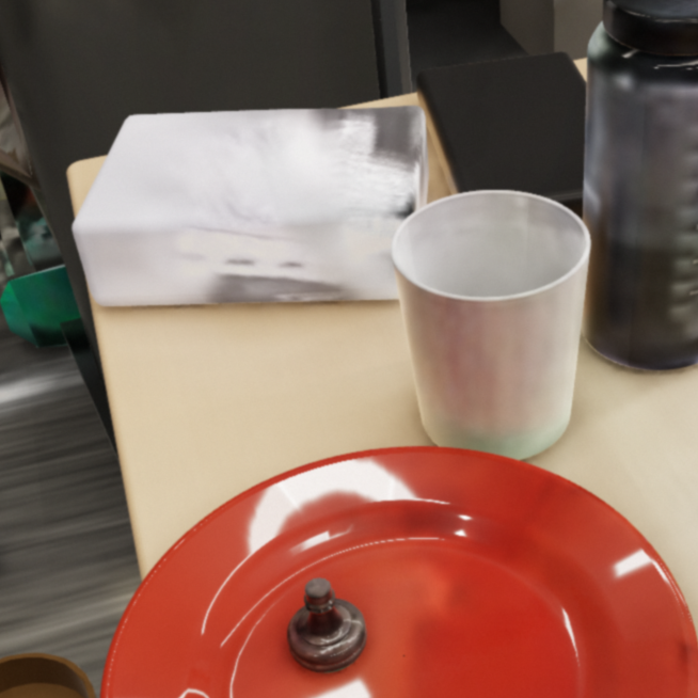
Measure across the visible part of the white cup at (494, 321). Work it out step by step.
Real size: about 9.2 cm
Edges: (401, 311), (580, 332)
Size in the image = sqrt((580 - 401)^2 + (332 - 311)^2) = 180 px
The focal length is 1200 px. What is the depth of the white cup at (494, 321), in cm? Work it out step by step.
Depth = focal length * real size / size in the image = 1200 * 9.2 / 180 = 61.3 cm
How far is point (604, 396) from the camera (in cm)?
68.5
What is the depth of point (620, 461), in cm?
64.5
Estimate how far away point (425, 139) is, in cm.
82.7
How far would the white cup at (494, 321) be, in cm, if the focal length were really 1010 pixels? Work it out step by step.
Depth = focal length * real size / size in the image = 1010 * 9.2 / 180 = 51.6 cm
